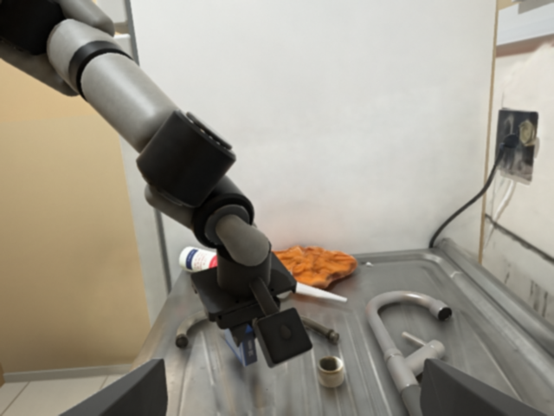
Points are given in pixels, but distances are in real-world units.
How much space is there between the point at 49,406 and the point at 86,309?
40.3 centimetres

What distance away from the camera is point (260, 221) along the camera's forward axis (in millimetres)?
771

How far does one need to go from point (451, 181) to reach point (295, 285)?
0.46 m

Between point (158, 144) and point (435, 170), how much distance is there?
586mm

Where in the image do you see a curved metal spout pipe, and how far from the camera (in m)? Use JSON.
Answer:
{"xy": [178, 341], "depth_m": 0.541}

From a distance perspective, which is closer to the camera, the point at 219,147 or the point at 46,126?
the point at 219,147

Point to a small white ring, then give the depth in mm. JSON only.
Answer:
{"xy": [334, 374], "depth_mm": 444}

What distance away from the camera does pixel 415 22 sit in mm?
669

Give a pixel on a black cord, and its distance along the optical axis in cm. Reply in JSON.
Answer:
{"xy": [479, 196], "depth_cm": 68.2}

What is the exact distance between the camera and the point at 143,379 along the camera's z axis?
0.08 metres

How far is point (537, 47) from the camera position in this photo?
55.9 cm

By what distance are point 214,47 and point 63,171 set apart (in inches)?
45.13

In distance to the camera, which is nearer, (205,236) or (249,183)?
(205,236)

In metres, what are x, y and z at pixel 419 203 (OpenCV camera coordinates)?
(0.273, -0.009, 0.762)

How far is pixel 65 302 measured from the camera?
1.72m

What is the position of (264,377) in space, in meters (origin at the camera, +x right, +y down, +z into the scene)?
(-0.015, 0.202, 0.475)

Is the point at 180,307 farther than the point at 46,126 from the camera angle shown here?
No

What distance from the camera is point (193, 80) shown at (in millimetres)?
694

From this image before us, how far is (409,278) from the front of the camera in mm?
680

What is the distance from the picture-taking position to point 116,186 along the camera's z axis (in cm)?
157.4
